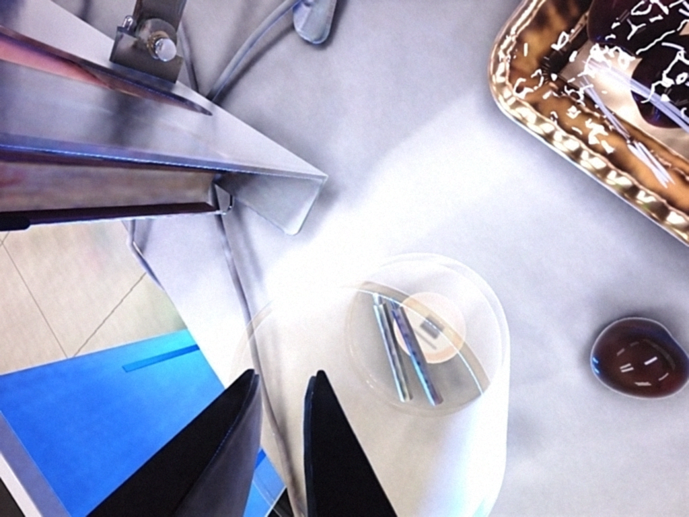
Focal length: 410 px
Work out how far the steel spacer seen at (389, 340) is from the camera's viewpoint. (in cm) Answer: 18.2 centimeters
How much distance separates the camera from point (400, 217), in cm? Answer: 18.8 centimeters
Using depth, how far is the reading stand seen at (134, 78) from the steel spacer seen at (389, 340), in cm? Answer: 14.5 centimeters
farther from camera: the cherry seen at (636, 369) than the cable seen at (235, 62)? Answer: no
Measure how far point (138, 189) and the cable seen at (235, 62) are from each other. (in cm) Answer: 8.4 centimeters
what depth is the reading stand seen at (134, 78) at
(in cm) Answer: 15.4 centimeters
